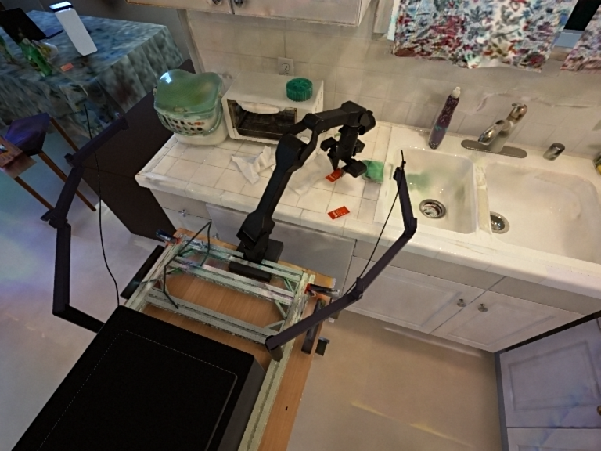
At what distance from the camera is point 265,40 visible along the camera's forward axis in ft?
3.828

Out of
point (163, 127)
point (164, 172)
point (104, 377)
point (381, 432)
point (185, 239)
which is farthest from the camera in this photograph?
point (163, 127)

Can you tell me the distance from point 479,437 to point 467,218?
43.82 inches

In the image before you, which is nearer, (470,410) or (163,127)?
(470,410)

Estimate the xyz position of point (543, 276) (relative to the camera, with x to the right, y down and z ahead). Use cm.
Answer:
(73.7, 15.3, 85.5)

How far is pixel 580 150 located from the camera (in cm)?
114.0

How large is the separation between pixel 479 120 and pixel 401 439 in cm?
149.4

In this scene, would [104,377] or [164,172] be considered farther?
[164,172]

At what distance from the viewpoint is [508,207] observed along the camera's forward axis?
123.7cm

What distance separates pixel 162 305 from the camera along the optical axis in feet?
2.753

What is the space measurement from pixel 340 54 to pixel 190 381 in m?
1.200

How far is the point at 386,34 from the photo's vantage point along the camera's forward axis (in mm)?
1001

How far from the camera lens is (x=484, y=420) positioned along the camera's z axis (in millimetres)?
1393

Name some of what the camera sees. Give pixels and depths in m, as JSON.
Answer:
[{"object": "white crumpled paper towel", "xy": [262, 160], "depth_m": 1.119}, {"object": "green curved lid", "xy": [181, 106], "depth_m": 1.050}, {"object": "green round scrubber", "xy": [302, 90], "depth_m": 1.032}]

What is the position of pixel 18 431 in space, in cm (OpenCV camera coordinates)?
(-139.6, 101.6, 139.4)

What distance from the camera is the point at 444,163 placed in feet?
3.980

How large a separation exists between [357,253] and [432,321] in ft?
2.059

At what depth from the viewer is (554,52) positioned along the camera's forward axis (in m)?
0.904
